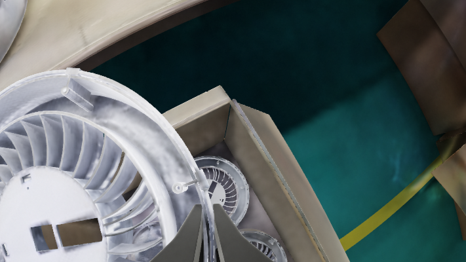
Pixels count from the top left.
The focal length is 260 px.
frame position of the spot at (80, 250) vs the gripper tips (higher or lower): lower
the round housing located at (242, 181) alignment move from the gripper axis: right by 75 mm; down by 231 mm
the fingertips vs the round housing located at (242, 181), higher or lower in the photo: lower
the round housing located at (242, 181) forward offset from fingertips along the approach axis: 342 mm
